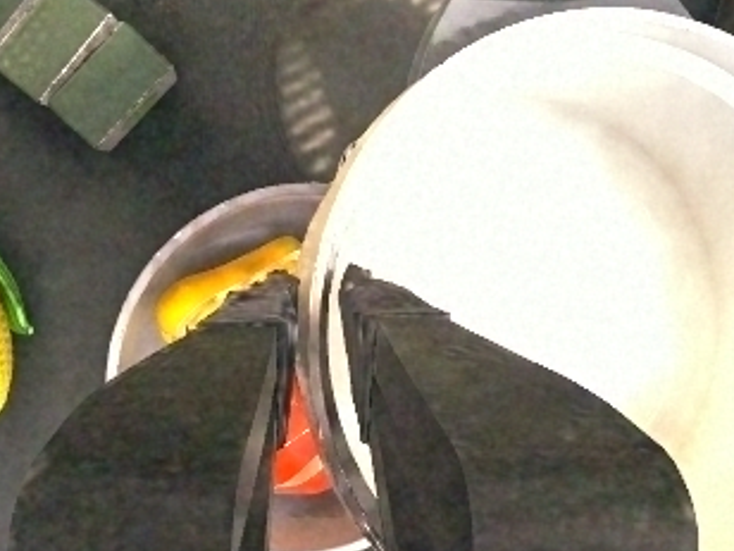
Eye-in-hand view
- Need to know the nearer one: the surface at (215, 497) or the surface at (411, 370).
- the surface at (215, 497)
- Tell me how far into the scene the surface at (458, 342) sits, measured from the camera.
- 107mm
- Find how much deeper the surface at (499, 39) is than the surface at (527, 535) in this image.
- 68mm
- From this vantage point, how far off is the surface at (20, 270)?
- 282mm
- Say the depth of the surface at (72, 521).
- 69mm
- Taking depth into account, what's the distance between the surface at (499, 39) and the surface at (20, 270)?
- 210mm
